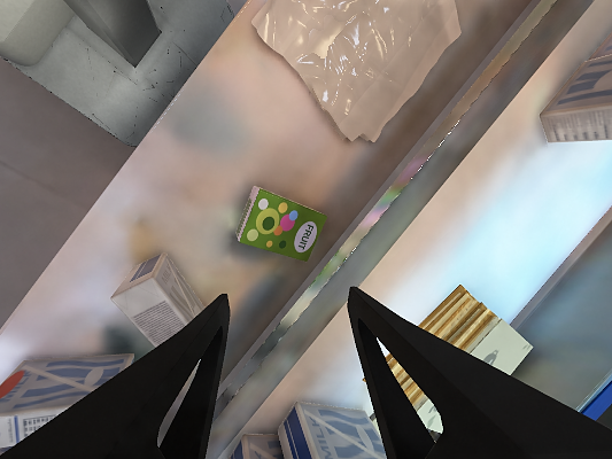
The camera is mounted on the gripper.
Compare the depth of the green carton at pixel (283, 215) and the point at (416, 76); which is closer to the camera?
the green carton at pixel (283, 215)
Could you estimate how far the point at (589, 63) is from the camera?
22.7 centimetres
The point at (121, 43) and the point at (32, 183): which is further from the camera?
the point at (32, 183)
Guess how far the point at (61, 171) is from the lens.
71.4 centimetres
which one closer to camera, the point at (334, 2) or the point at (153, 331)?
the point at (153, 331)
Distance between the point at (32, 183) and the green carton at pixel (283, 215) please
106.7 centimetres
